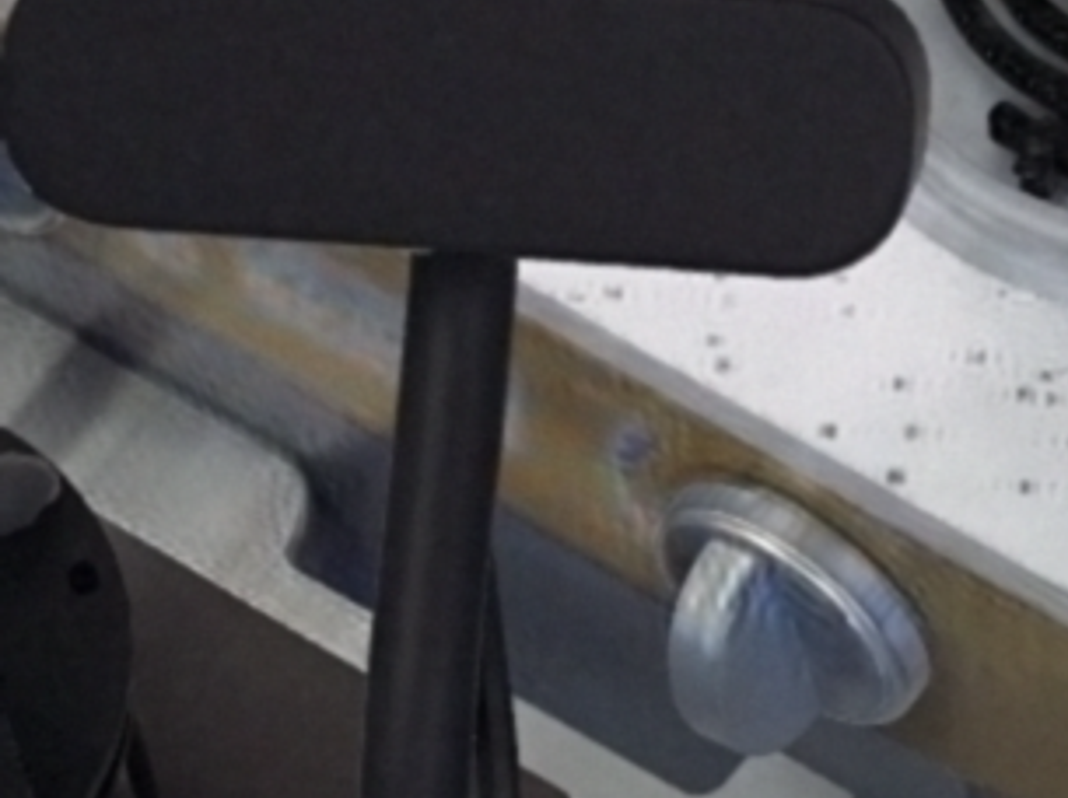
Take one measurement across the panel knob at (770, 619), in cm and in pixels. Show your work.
Physical size ≈ 3.1 cm
Opposite edges: (669, 661), (829, 596)
Apparent size = sqrt((829 - 669)^2 + (661 - 596)^2) = 173 px
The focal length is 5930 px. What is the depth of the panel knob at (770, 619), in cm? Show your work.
Distance from the camera = focal length * physical size / apparent size = 5930 * 3.1 / 173 = 106.3 cm
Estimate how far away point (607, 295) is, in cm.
102.5
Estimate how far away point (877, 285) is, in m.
1.025
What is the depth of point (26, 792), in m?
0.814
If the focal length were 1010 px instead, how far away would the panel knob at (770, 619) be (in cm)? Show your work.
Distance from the camera = focal length * physical size / apparent size = 1010 * 3.1 / 173 = 18.1 cm
